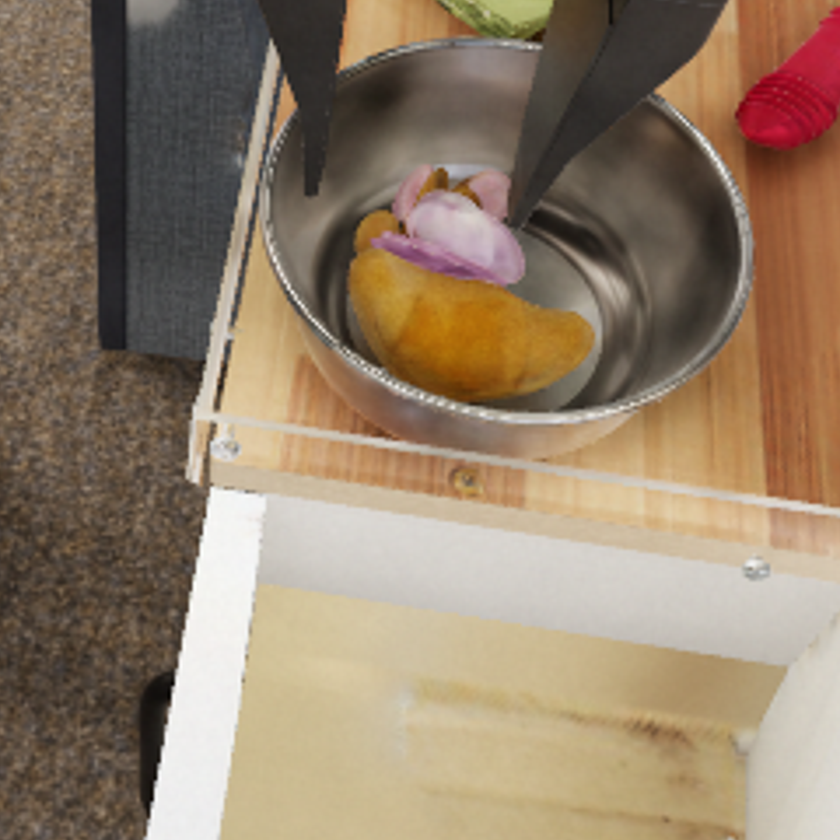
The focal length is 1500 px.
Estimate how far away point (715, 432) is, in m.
0.379
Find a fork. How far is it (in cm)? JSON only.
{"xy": [806, 106], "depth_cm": 42.9}
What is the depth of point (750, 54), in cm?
45.9
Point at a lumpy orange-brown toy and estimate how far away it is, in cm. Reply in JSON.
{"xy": [418, 327], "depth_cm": 35.7}
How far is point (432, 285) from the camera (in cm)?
36.1
